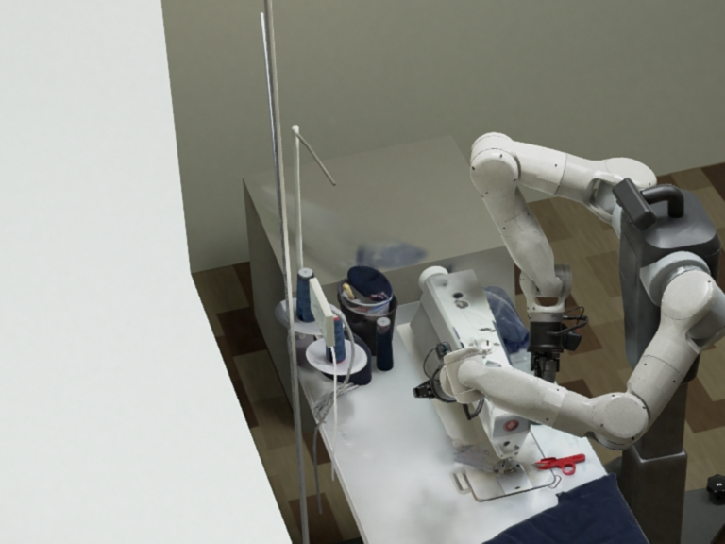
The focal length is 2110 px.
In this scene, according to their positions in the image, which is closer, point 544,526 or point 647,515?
point 544,526

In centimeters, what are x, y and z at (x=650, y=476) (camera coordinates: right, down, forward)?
(64.2, 45.5, 469.2)

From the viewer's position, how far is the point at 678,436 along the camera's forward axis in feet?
15.249

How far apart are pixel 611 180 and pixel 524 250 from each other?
24.6 cm

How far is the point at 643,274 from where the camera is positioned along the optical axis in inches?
168.62

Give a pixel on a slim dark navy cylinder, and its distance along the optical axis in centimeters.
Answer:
(381, 342), 475.3 centimeters

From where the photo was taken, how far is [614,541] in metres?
4.347

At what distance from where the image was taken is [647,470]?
4678mm

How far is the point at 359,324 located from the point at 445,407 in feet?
0.909

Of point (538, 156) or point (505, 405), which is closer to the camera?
point (505, 405)

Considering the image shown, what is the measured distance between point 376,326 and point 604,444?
793 millimetres

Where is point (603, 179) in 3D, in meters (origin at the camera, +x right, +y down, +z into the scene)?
(0.510, -0.195, 4.456)

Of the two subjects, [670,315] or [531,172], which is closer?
[670,315]

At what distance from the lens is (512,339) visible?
4.834 metres

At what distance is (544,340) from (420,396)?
410 millimetres

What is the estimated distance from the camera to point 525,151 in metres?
4.453

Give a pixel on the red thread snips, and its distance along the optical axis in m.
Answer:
[553,463], 4.539 m

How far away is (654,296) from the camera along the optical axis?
4.270m

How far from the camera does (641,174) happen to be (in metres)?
4.468
